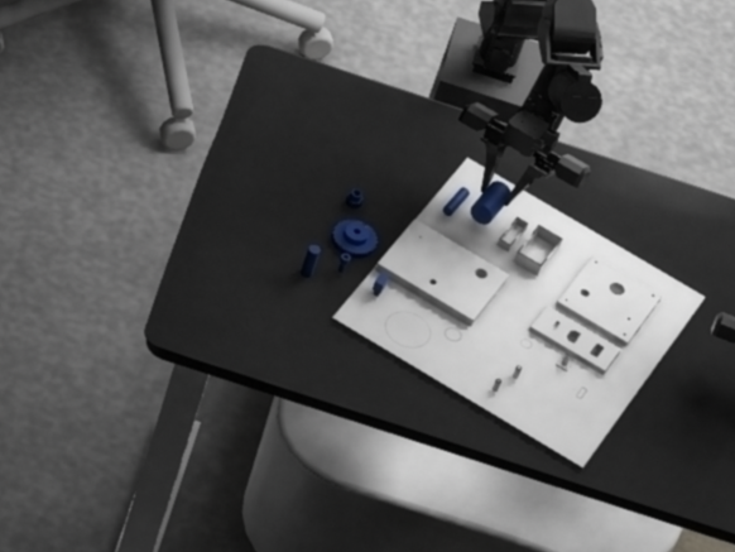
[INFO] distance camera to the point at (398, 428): 4.27 metres.
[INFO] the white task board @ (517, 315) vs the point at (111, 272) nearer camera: The white task board @ (517, 315).
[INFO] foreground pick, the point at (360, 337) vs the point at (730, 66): The point at (360, 337).
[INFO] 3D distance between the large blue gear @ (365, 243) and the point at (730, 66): 1.91 metres.
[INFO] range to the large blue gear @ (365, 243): 4.44 metres.
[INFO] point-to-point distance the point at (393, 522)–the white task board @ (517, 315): 0.64 metres.
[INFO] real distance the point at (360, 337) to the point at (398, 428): 0.14 metres.
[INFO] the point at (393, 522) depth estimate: 4.95 metres.
